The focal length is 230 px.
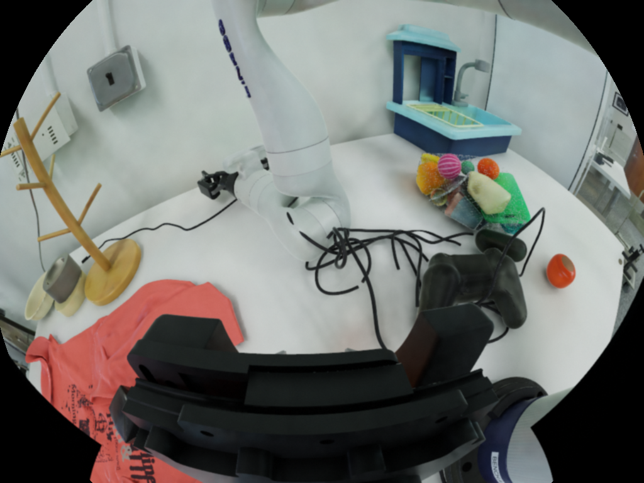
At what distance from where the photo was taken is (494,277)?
19.4 cm

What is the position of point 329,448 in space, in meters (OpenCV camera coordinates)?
(0.001, 0.036, 0.028)

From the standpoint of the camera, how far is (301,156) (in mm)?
215

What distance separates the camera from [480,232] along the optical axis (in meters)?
0.279

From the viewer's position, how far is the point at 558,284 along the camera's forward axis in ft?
0.712

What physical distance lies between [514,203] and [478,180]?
0.078 metres

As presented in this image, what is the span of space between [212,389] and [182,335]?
0.046ft

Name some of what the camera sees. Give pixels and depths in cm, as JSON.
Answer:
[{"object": "red toy tomato", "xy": [559, 270], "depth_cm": 21.3}, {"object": "blue toy sink", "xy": [417, 119], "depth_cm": 47.1}, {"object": "wooden mug tree", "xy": [100, 290], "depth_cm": 27.5}, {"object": "grey tape roll", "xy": [64, 270], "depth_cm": 24.1}]

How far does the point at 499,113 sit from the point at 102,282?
1289 millimetres

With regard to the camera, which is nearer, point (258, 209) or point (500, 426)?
point (500, 426)

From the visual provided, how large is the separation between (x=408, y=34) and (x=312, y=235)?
0.564 metres

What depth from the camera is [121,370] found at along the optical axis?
181 millimetres

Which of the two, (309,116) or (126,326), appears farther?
(126,326)

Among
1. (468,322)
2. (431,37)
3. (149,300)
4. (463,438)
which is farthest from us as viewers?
(431,37)

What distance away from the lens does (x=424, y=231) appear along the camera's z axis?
0.339 m

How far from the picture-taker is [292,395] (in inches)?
1.28

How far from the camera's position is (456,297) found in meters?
0.214

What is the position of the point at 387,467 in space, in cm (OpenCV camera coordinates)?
(1.2, 4.3, 2.7)
